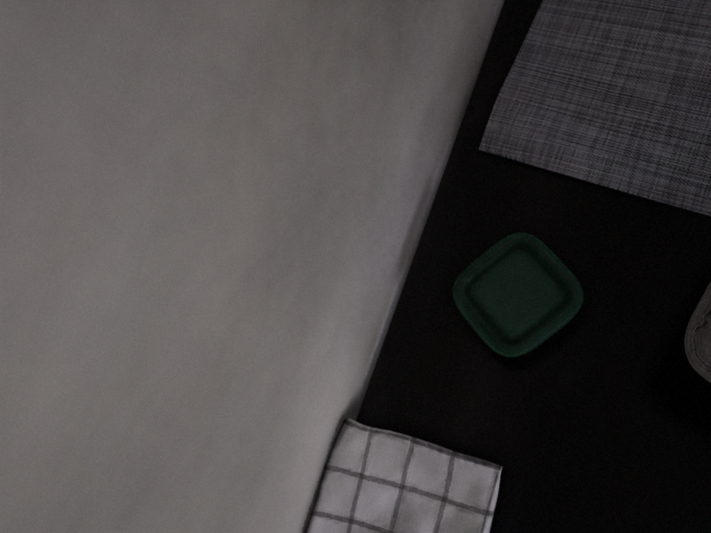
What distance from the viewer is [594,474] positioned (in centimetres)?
53.6

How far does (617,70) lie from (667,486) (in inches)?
14.84

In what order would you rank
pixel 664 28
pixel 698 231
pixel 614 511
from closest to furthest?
pixel 614 511 → pixel 698 231 → pixel 664 28

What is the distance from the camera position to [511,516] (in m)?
0.54

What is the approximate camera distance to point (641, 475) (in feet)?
1.73

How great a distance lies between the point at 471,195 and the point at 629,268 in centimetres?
15.7

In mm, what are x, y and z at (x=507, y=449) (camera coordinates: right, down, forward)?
(129, 155, 560)

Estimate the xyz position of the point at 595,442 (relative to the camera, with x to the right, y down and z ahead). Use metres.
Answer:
(0.197, 0.144, 0.542)

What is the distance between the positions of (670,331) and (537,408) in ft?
0.42

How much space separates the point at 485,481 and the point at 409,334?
0.14 metres

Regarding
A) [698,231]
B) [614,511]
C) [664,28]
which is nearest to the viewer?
[614,511]

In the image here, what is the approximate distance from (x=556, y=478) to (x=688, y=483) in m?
0.10

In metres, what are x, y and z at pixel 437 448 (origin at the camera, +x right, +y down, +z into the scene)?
(0.069, 0.154, 0.558)

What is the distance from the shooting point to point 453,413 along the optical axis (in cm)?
58.1

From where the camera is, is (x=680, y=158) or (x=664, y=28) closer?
(x=680, y=158)

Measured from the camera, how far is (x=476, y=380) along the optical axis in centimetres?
58.4

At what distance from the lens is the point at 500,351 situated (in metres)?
0.55

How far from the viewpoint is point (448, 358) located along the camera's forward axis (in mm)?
596

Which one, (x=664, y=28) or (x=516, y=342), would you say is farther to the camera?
(x=664, y=28)

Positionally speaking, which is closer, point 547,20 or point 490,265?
point 490,265

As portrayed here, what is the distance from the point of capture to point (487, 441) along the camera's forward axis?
0.57 m

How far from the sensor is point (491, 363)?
0.58 m

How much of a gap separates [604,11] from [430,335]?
0.36 metres
